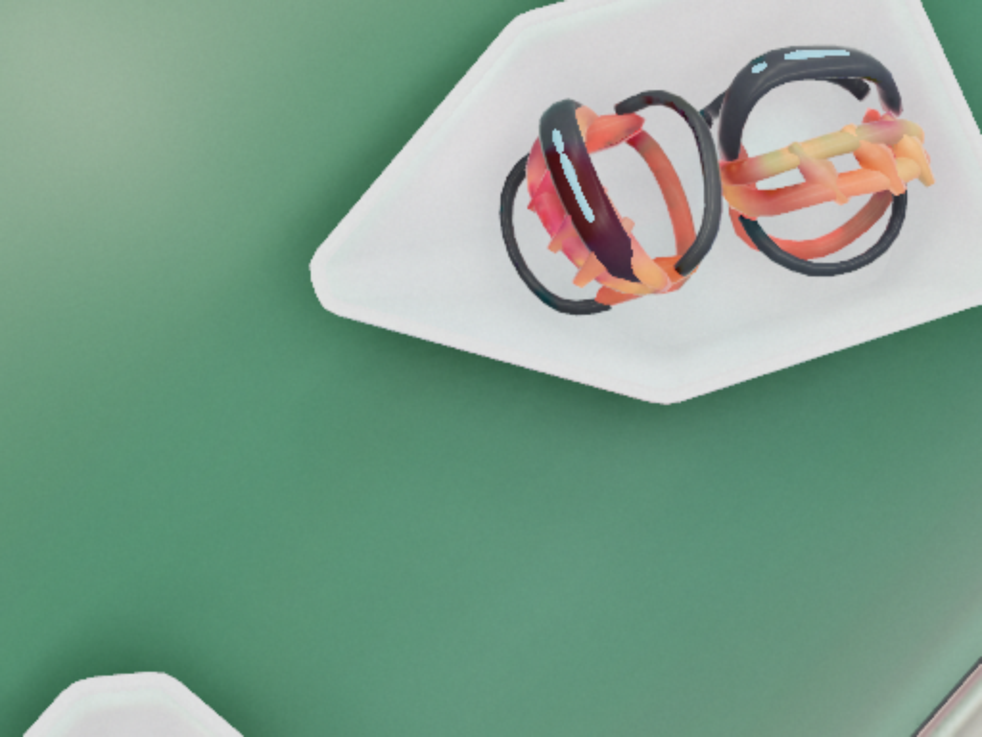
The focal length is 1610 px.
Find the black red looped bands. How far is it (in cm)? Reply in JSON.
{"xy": [564, 158], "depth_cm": 29.5}
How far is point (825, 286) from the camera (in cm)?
33.1
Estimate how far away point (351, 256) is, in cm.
30.3
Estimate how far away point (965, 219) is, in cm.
32.0
